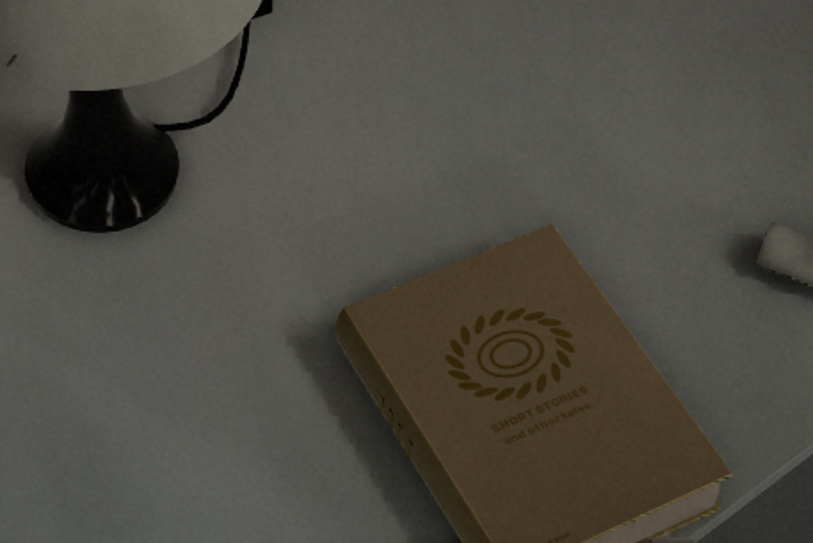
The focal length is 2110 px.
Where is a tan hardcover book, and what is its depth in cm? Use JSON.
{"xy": [532, 451], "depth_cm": 127.9}
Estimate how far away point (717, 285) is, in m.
1.416
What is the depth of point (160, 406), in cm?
133.9
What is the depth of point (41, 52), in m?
1.231
